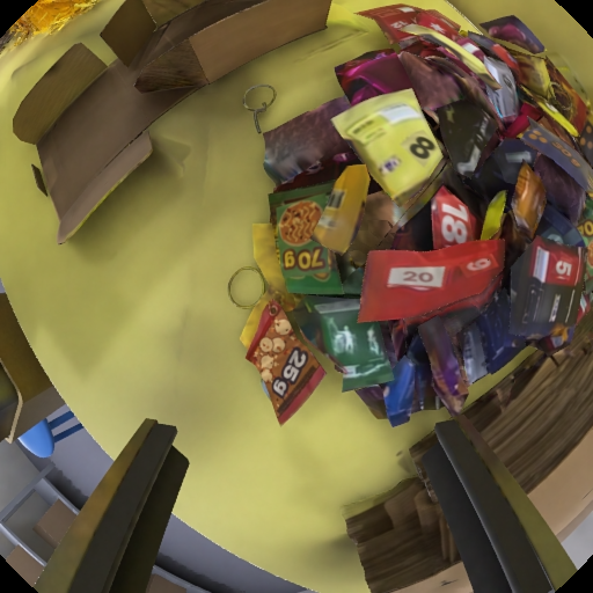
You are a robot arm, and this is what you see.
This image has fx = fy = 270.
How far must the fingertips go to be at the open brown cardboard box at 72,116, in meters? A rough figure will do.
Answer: I'd put it at 0.30 m.
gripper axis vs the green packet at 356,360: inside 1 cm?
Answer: Nope
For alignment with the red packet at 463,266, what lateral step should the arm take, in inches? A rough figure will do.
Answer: Looks like 3 in to the right.
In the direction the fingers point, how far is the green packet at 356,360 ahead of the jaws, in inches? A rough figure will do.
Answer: Roughly 2 in.
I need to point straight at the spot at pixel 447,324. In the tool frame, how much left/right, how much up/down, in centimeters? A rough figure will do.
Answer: Move 8 cm to the right and 2 cm up.
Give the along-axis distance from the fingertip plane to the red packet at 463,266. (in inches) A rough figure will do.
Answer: Roughly 1 in.
